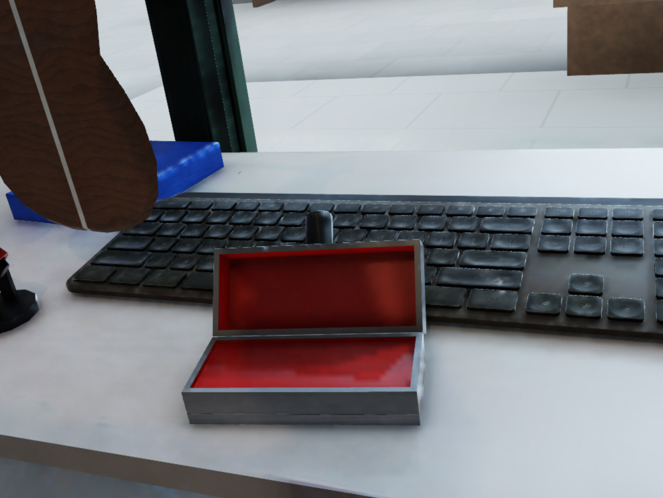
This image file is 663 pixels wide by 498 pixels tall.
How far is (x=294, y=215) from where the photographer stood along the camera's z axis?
48.1cm

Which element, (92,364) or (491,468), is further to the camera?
(92,364)

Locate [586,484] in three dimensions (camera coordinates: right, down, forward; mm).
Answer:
(93, 86, 261)

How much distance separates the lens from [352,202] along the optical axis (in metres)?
0.49

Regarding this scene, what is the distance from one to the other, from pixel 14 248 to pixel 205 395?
304 millimetres

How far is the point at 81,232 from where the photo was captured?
55.5 centimetres

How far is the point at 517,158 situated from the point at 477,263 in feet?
0.68

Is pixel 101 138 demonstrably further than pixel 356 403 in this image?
Yes

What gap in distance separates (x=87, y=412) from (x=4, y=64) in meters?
0.20

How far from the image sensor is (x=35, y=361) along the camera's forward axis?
1.283 feet

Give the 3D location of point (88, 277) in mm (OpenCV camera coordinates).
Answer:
(-155, 18, 455)

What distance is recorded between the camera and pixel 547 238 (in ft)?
1.33

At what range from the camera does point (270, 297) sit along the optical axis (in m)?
0.37

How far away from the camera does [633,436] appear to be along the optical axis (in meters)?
0.28

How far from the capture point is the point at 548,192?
1.651ft

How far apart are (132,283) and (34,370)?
8.0 centimetres

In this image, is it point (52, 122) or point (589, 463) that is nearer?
point (589, 463)

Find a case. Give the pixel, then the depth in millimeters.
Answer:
(329, 321), 358 millimeters
